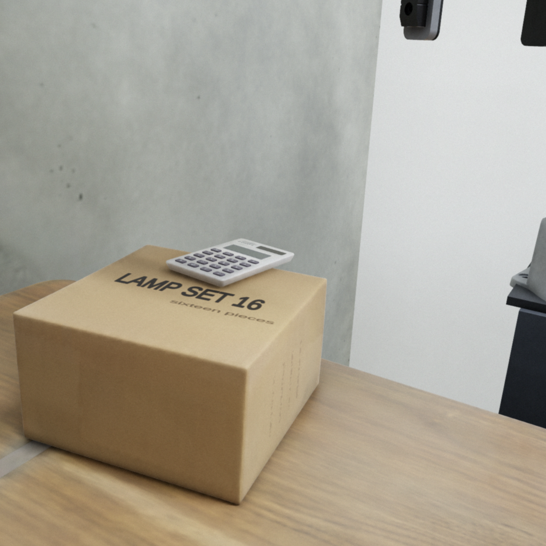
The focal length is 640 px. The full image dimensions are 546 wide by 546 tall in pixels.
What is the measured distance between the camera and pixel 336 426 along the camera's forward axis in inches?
17.33

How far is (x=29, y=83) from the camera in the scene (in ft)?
1.995

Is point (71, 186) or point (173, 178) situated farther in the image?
point (173, 178)

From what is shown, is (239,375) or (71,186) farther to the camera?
(71,186)

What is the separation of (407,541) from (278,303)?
0.160 meters

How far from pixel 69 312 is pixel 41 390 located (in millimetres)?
52

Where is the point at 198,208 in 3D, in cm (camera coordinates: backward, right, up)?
(-87.7, -10.3, 8.9)

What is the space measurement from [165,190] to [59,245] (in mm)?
175

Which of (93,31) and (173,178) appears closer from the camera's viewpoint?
(93,31)

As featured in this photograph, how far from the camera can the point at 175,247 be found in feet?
2.795

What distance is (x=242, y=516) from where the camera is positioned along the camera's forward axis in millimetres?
352

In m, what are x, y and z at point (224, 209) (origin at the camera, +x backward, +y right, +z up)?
(-0.932, -0.071, 0.093)

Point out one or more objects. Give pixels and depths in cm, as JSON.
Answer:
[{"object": "calculator", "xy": [230, 257], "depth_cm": 47.2}, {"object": "cardboard box", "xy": [125, 392], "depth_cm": 36.5}]

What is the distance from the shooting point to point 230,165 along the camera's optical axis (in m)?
0.922

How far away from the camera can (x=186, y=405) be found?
0.352 metres

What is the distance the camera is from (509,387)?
2.265ft

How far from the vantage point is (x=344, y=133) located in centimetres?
122.9

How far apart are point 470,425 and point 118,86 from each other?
51.0 centimetres
